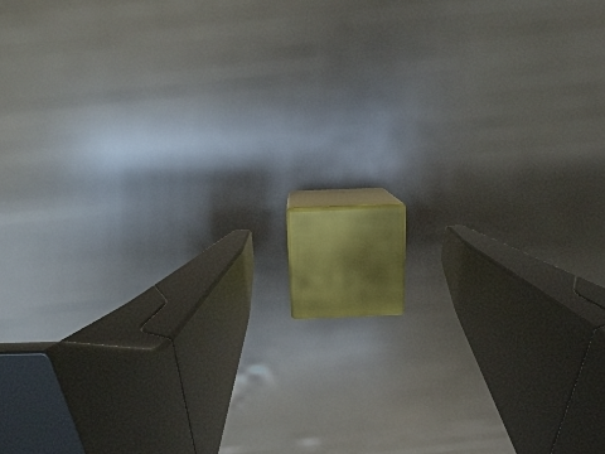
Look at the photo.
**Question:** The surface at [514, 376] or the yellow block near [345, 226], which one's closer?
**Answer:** The surface at [514, 376]

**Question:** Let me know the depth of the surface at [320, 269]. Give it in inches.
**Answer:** 4.0in

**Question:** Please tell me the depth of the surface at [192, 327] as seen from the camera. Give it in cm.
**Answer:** 6.7cm

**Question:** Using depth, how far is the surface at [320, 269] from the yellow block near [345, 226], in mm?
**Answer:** 12mm

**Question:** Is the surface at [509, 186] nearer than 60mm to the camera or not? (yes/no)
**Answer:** No

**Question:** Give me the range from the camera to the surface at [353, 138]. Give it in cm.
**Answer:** 12.3cm

